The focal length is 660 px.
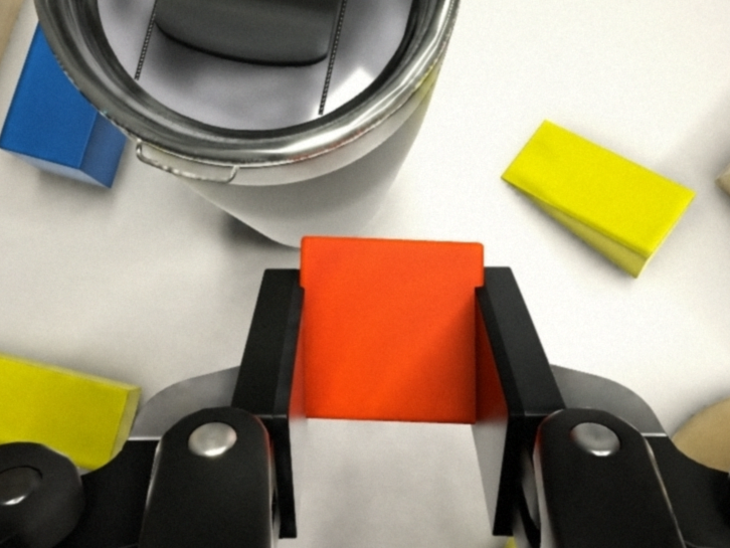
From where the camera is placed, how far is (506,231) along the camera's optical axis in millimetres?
251

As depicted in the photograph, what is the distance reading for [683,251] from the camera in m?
0.251

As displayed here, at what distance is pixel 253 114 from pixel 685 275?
198mm

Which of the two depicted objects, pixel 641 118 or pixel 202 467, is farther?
pixel 641 118

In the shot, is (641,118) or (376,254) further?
(641,118)

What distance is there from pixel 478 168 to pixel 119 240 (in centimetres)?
13.9

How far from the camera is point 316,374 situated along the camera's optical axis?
10.3cm

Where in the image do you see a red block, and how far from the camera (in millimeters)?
[393, 307], 103 millimeters

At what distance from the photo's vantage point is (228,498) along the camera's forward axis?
0.206 feet

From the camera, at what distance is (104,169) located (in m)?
0.239

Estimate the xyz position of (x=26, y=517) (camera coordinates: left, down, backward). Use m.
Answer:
(0.031, 0.022, -0.061)

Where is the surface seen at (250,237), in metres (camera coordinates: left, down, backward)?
(0.043, -0.014, -0.249)

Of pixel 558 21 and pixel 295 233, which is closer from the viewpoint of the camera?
pixel 295 233

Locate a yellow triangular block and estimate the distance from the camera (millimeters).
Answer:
[598, 201], 237 millimeters

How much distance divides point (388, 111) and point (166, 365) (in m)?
0.170

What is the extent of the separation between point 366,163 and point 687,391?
18.1 centimetres

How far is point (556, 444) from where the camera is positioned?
0.069 meters

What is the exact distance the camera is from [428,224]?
25.1 centimetres

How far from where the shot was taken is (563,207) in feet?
0.786
